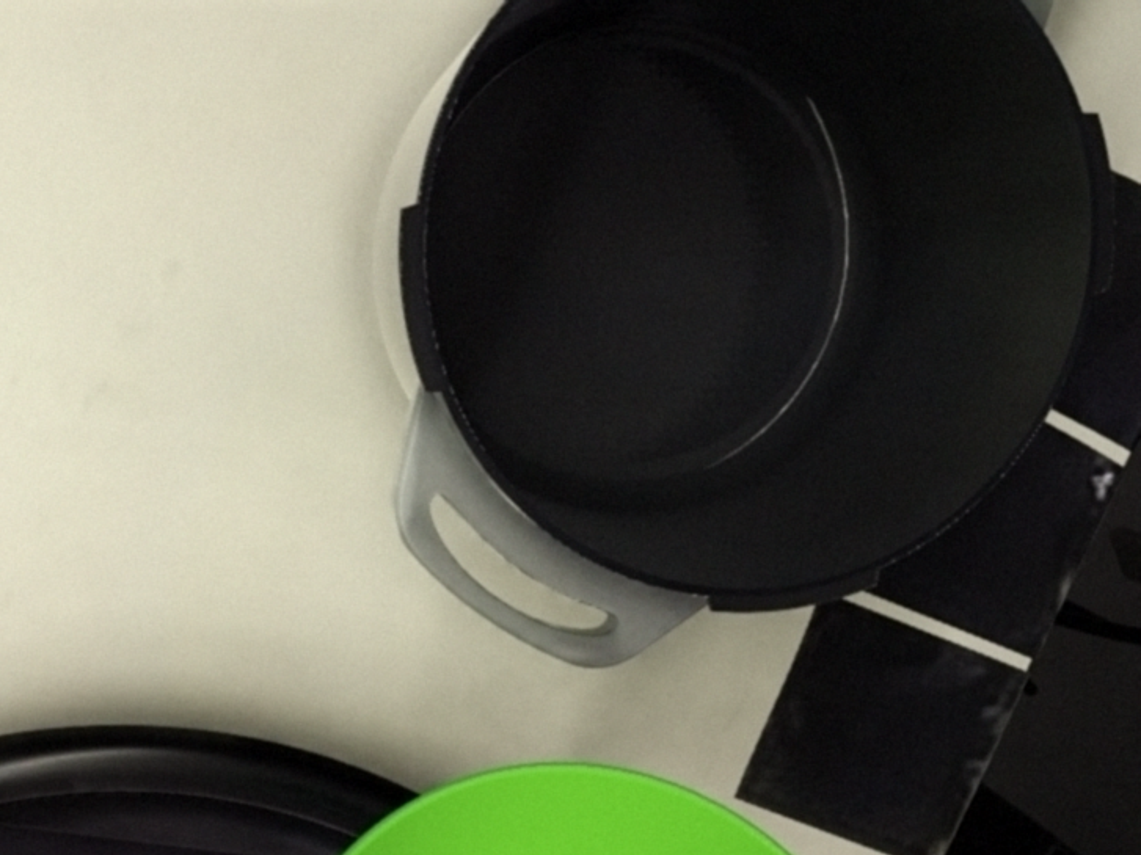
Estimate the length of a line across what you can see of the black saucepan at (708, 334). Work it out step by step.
Real size ≈ 11.8 cm
Opposite edges: (381, 334), (1084, 334)
Apparent size = 1084 - 381 = 703 px
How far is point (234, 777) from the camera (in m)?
0.351
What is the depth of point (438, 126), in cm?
27.6
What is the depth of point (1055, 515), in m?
0.385
